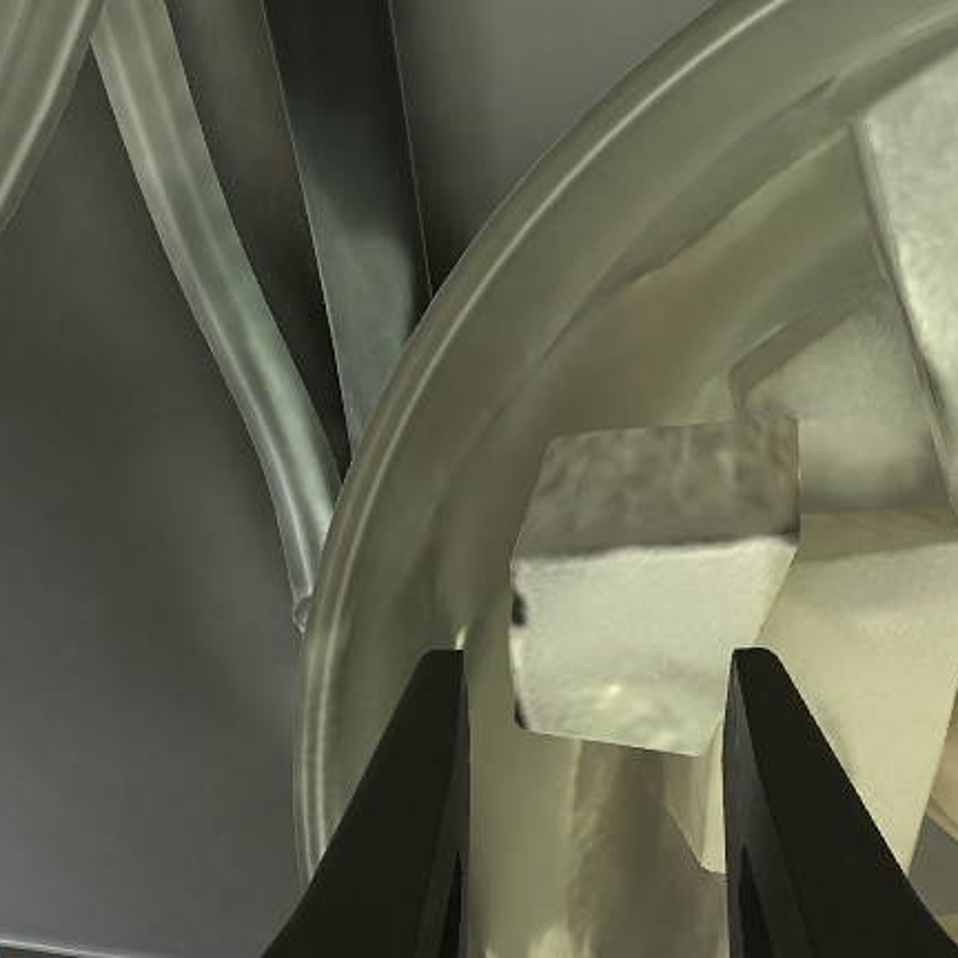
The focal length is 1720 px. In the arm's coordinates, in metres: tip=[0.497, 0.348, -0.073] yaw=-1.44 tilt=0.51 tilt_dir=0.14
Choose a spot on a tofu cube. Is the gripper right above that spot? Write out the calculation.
Tofu cube: pixel (644, 648)
Spot straight below the gripper: (592, 590)
Error right in the picture ~ 0.006 m
Error up in the picture ~ -0.008 m
Picture right, in the arm's axes = (cos(yaw), sin(yaw)) = (cos(-1.44), sin(-1.44)) = (0.130, -0.991)
Picture up, in the arm's axes = (-sin(yaw), cos(yaw)) = (0.991, 0.130)
Move = error right * picture right + error up * picture up = 0.006 * (0.130, -0.991) + (-0.008) * (0.991, 0.130) = (-0.007, -0.007) m
Goal = tip + move = (0.497, 0.348) + (-0.007, -0.007) = (0.490, 0.341) m
Length of the move = sqrt((-0.007)**2 + (-0.007)**2) = 0.010 m
Lined up (within 0.02 m)? 0.010 < 0.02, so yes
